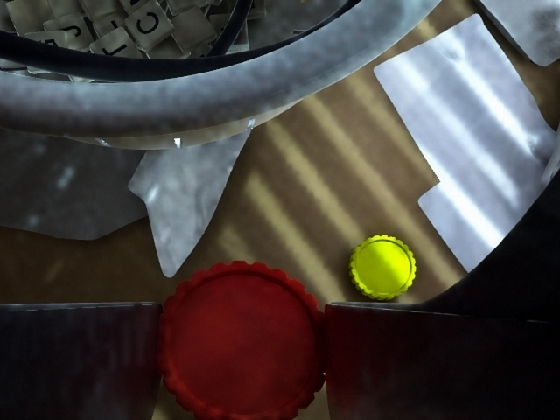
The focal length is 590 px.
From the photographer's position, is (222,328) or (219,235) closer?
(222,328)

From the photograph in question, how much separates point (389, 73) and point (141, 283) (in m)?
0.177

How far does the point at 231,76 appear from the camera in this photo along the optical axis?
15.2cm

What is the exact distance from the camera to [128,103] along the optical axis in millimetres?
149

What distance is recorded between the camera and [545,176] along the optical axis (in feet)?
1.042

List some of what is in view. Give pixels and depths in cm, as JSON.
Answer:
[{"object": "letter tile", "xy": [153, 31], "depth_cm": 28.9}, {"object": "yellow disc", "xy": [375, 255], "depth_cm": 30.2}, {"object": "red disc", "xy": [272, 361], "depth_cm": 11.0}]

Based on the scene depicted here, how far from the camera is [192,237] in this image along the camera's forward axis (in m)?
0.288

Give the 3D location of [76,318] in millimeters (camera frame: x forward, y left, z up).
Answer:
(69, 24, -13)

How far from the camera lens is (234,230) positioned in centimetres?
30.7

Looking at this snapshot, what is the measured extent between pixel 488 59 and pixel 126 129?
0.253 metres

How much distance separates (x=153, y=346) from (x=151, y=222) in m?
0.174

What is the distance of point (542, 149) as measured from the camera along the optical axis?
32.4 cm

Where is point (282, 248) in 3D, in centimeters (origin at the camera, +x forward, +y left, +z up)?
(30.6, -0.1, -2.0)

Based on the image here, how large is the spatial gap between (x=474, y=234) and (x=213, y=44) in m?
0.168

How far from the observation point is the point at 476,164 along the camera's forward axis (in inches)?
12.70

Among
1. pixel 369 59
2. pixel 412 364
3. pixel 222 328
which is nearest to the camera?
pixel 412 364

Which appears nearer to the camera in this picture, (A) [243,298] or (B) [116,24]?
(A) [243,298]

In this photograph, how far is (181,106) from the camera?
15.0 centimetres
